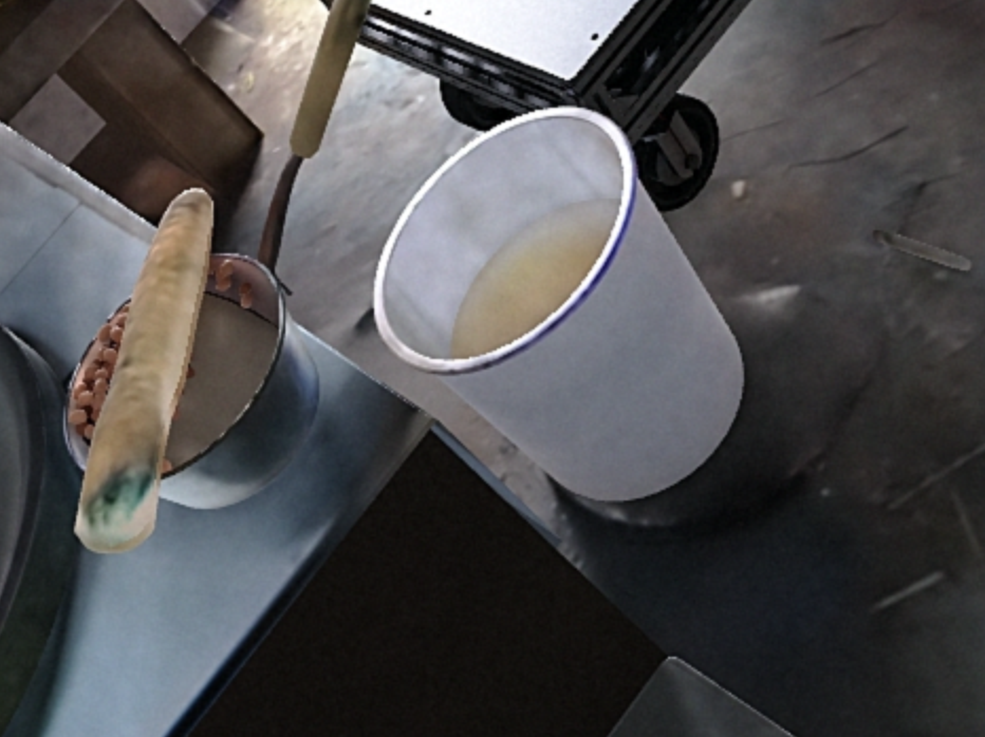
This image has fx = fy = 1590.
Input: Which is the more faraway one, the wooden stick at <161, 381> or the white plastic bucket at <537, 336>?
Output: The white plastic bucket, it's more distant.
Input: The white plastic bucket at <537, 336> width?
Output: 0.29 m
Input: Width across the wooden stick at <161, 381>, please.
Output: Something like 0.04 m.
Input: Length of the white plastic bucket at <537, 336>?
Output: I'd put the white plastic bucket at <537, 336> at 0.43 m.
